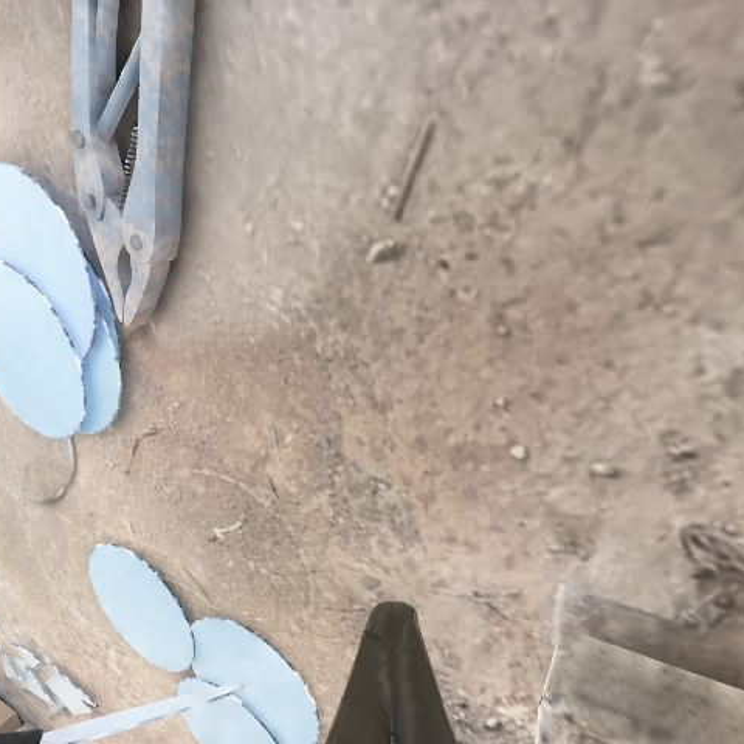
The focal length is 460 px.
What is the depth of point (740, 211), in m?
0.126
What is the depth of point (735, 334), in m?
0.136
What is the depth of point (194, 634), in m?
0.331
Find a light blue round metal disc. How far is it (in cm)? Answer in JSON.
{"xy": [192, 706], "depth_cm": 18.2}
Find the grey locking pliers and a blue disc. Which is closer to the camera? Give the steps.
Grey locking pliers: pixel (129, 222), depth ≈ 20.6 cm
Blue disc: pixel (273, 687), depth ≈ 30.7 cm
Depths: 20.6 < 30.7
Closer: grey locking pliers
